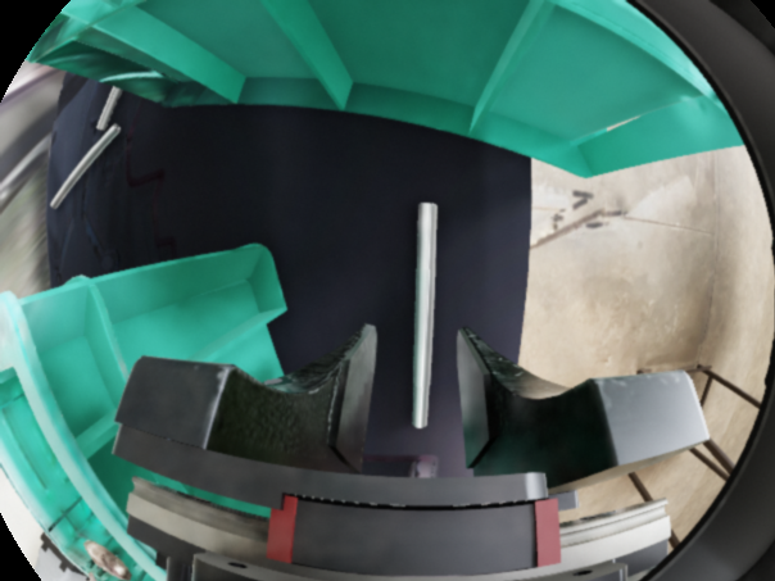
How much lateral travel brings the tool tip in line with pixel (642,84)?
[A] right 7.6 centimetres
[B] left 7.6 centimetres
A
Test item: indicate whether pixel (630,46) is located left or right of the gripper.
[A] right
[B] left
A
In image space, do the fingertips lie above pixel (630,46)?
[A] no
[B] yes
A
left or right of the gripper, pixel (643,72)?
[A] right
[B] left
A
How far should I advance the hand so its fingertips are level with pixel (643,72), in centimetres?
1.6 centimetres.
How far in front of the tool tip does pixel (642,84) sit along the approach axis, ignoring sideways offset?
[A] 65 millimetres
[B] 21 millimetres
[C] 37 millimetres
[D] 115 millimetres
B
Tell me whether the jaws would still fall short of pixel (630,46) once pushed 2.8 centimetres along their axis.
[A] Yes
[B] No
B
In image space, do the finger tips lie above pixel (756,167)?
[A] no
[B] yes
A
